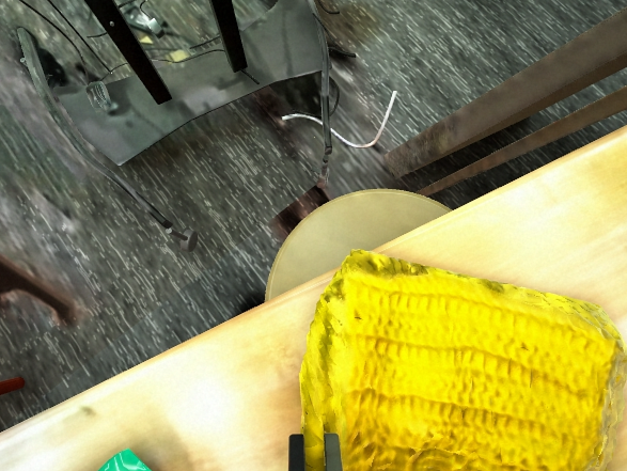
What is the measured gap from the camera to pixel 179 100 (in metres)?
1.046

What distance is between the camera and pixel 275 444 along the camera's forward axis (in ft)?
0.651

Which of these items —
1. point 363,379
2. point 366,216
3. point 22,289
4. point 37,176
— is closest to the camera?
point 363,379

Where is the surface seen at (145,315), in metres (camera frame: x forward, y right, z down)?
(1.144, -0.571, 0.272)

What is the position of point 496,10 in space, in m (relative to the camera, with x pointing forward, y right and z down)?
(1.430, 0.758, -0.937)

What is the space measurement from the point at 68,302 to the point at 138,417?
3.946 ft

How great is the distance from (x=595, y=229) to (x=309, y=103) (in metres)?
1.224

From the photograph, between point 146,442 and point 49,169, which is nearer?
point 146,442

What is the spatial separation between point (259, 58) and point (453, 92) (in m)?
0.769

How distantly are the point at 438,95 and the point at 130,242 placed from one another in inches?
50.51

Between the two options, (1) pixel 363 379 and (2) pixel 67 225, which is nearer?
(1) pixel 363 379

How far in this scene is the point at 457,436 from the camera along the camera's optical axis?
19.3cm

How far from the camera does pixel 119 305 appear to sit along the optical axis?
1.148 metres

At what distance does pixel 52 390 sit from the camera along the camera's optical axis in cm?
108.9

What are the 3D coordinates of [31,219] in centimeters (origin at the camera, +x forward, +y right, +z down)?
(119.7, -101.7, -5.8)

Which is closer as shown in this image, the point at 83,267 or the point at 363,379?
the point at 363,379

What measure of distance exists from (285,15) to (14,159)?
1128 millimetres

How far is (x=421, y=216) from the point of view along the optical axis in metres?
0.499

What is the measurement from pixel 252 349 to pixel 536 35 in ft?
5.799

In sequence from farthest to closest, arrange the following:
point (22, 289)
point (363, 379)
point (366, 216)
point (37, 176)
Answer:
point (37, 176)
point (22, 289)
point (366, 216)
point (363, 379)

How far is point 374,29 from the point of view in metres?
1.395

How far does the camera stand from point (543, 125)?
4.362 ft

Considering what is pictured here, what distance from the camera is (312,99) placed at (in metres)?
1.324
